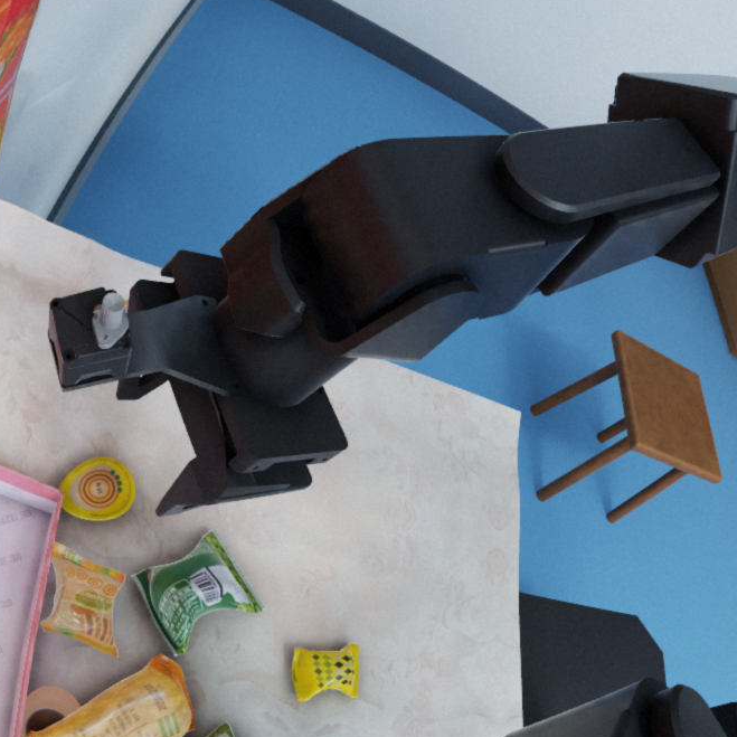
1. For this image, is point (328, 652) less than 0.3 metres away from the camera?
no
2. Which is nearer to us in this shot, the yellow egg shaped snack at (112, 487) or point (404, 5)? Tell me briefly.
Closer: the yellow egg shaped snack at (112, 487)
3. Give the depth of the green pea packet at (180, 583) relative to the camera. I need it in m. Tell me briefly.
Close to 0.360 metres.
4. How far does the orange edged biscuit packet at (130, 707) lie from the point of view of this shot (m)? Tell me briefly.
It's roughly 0.316 metres from the lens.
